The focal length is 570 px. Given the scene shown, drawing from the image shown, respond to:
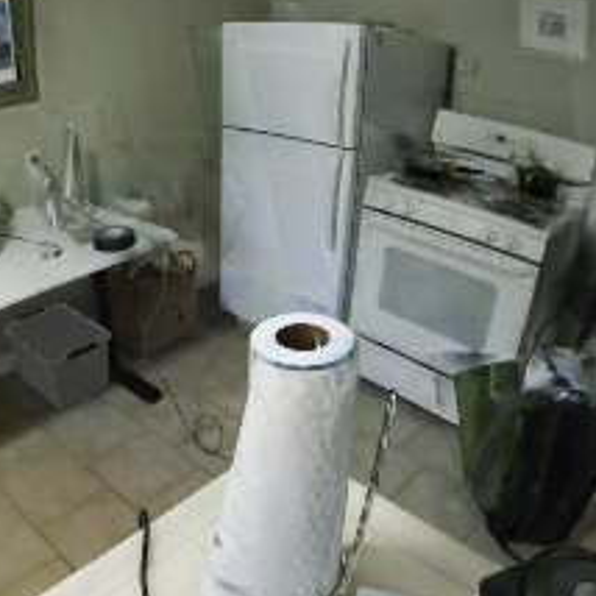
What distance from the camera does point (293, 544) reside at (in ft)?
1.469

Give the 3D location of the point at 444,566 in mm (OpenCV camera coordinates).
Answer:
(170, 291, 568)

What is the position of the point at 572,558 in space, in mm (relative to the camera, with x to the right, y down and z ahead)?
(188, 163, 319)

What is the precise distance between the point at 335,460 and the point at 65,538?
5.038ft

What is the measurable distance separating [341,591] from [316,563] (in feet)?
0.277

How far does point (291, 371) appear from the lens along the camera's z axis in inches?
15.14

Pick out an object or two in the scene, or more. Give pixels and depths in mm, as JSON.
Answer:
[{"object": "white paper towel roll", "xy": [299, 544], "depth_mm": 449}]

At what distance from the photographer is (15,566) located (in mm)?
1460

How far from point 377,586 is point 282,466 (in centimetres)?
23.8

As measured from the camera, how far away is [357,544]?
0.524 m

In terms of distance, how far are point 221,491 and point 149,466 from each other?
4.662 ft

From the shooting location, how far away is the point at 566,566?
312 millimetres

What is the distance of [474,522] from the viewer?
71.14 inches

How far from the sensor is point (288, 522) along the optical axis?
1.430 feet

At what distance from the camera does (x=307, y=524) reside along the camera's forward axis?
0.442 metres
